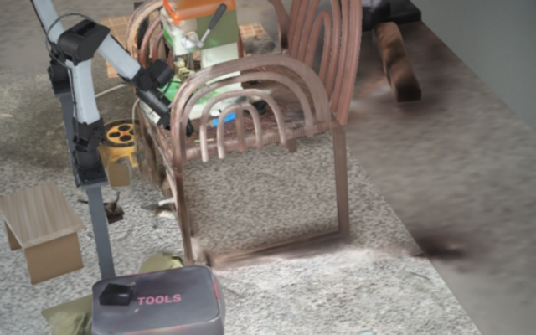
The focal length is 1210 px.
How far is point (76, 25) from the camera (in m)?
3.38
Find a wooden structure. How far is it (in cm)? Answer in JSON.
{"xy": [47, 235], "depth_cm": 365.9}
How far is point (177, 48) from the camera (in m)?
3.66
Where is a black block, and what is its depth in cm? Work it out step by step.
Location: (127, 292)
Edge pixels: (100, 294), (133, 294)
Size in the image = 133 − 100 = 33 px
Real size ≈ 9.3 cm
Depth = focal length × real size / size in the image = 1210 × 9.3 / 33 = 341.0 cm
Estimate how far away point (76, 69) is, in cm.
334.5
